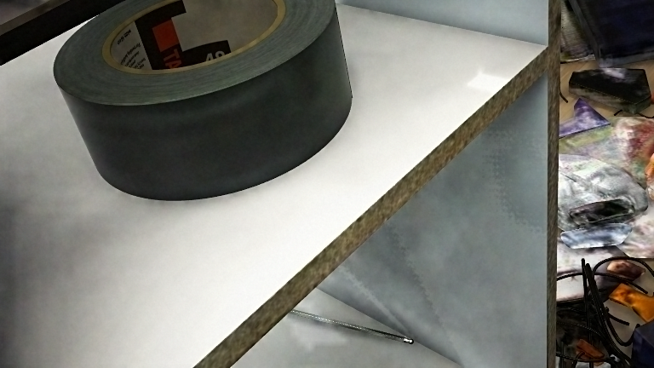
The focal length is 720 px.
depth to the black angular box at pixel (632, 92) = 132.8 cm.
how much farther the tangled black cables at pixel (588, 332) is than point (8, 79) = 48.7 cm.
the hex key at pixel (341, 323) camera distance = 62.4 cm.
farther item, point (647, 111) vs point (212, 279) = Point (647, 111).
nearest pick (point (538, 139), point (565, 356)) = Point (538, 139).
point (405, 62) depth = 36.2 cm.
point (636, 365) depth = 87.8 cm.
